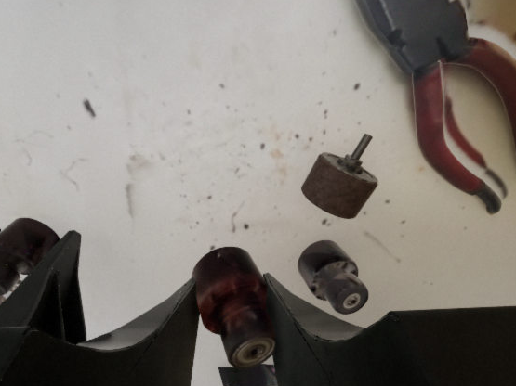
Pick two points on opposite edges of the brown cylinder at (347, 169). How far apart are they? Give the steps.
Real size ~ 4.7 cm
Opposite edges: (322, 209), (370, 136)
Size in pixels = sqrt((370 - 322)**2 + (209 - 136)**2) = 87 px
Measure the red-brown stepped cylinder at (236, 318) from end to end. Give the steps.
Real size ~ 5.3 cm
Opposite edges: (222, 247), (247, 368)
Size in pixels = sqrt((247 - 222)**2 + (368 - 247)**2) = 124 px
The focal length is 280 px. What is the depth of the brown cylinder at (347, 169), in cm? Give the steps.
Depth = focal length * real size / size in pixels = 280 * 4.7 / 87 = 15.1 cm
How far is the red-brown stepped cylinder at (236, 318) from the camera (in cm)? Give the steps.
Depth = focal length * real size / size in pixels = 280 * 5.3 / 124 = 12.0 cm
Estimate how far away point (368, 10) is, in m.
0.13
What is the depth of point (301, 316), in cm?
8.0
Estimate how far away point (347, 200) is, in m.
0.15
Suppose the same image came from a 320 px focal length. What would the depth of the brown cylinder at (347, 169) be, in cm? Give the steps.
Depth = focal length * real size / size in pixels = 320 * 4.7 / 87 = 17.3 cm
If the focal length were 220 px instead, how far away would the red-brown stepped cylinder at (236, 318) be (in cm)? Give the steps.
Depth = focal length * real size / size in pixels = 220 * 5.3 / 124 = 9.4 cm
